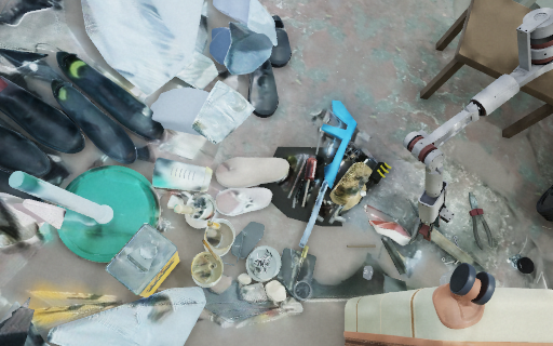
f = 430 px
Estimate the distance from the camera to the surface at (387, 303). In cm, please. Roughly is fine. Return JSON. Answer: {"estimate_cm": 86}
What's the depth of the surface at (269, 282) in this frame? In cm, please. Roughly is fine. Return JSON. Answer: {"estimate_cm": 109}
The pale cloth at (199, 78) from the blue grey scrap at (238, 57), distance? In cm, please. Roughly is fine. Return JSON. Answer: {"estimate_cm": 13}
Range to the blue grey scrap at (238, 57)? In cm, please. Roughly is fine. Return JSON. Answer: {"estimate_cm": 121}
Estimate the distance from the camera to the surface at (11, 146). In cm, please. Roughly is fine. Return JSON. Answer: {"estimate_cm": 106}
